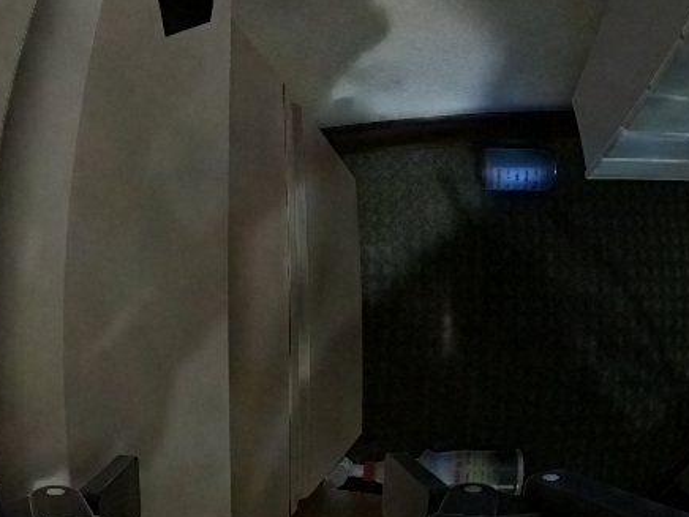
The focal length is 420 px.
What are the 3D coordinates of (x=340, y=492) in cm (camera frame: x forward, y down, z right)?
(58.9, 36.0, 0.8)

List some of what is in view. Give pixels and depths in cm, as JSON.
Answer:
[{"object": "blue can", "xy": [501, 166], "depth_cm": 61.7}]

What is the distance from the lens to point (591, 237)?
629mm

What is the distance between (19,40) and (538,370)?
0.72 metres

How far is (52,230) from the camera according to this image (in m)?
0.10

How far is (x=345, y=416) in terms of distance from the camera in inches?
19.58

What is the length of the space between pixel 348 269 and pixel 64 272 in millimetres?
462

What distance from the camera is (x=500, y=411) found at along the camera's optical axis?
2.056 feet

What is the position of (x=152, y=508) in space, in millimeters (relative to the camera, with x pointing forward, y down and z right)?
(119, 89, -63)

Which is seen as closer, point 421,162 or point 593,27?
point 593,27

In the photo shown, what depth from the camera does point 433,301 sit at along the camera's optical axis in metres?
0.68

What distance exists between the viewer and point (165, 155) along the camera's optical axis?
0.479ft

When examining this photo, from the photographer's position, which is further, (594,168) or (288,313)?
(594,168)

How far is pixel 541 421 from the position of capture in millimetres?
607

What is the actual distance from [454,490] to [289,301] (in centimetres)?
26.7

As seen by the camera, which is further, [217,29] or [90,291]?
[217,29]

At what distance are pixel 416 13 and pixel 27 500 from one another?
1.528 feet

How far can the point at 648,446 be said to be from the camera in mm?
550
